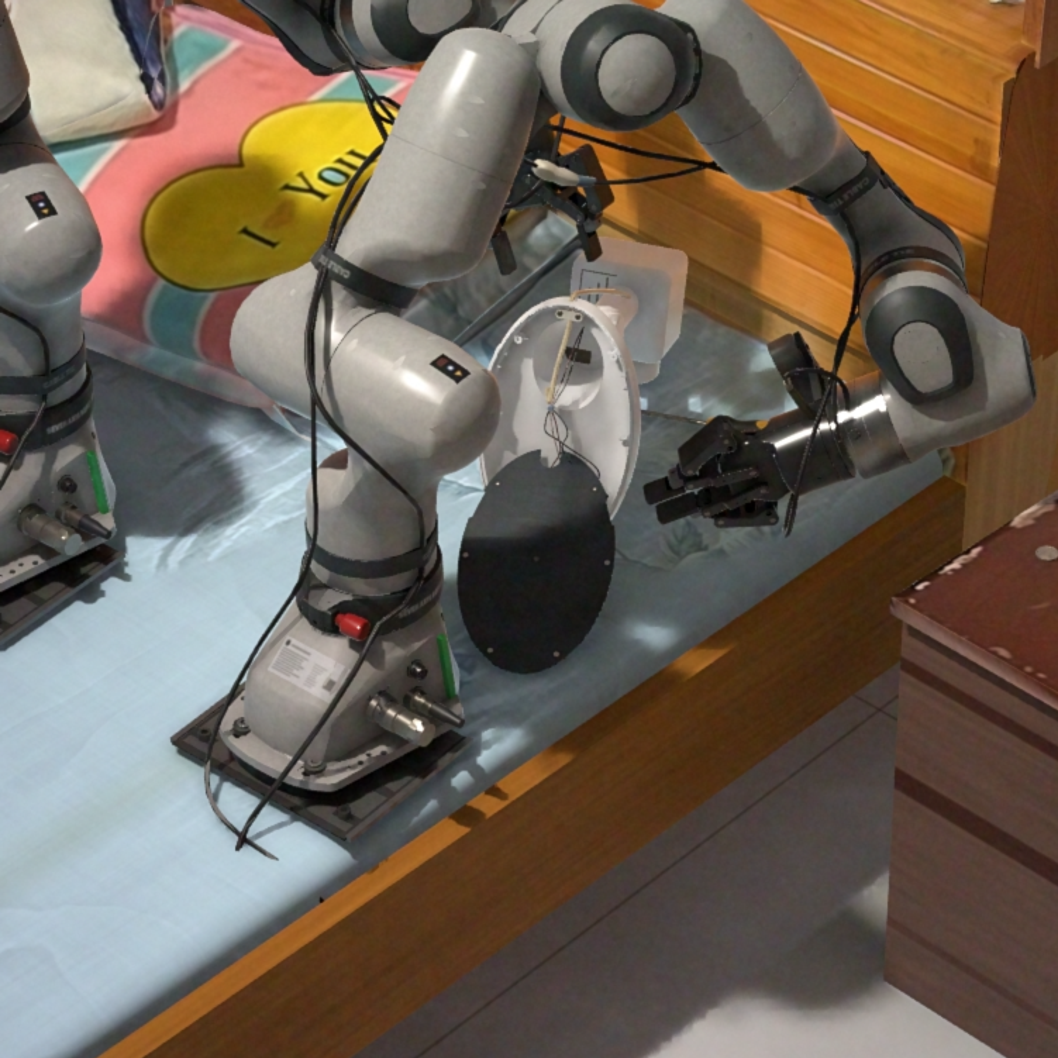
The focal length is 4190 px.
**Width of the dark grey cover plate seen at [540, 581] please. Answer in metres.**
~0.14 metres

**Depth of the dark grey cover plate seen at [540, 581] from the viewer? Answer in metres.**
~3.80 metres

